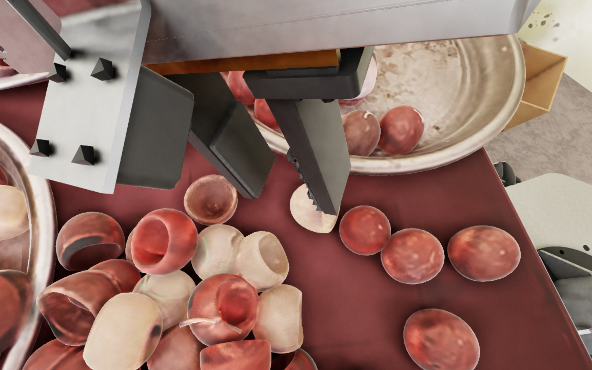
depth of the red cup located at (x=169, y=245) - 12.7 cm
point (x=247, y=300) distance from viewpoint - 14.3 cm
more remote of point (x=197, y=306) and point (x=379, y=252) - Point (x=379, y=252)
